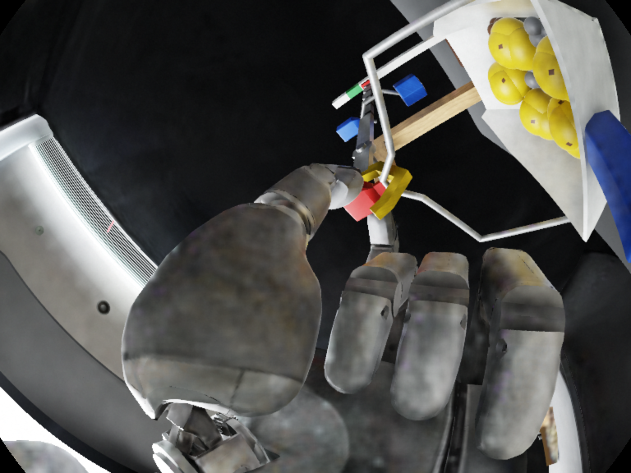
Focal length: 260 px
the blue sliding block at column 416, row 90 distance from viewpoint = 17 cm
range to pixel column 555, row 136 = 7 cm
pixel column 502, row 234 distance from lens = 12 cm
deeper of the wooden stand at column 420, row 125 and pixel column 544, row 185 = the wooden stand at column 420, row 125
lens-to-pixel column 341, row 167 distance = 11 cm
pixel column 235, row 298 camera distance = 4 cm
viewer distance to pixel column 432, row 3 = 21 cm
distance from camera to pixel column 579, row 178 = 8 cm
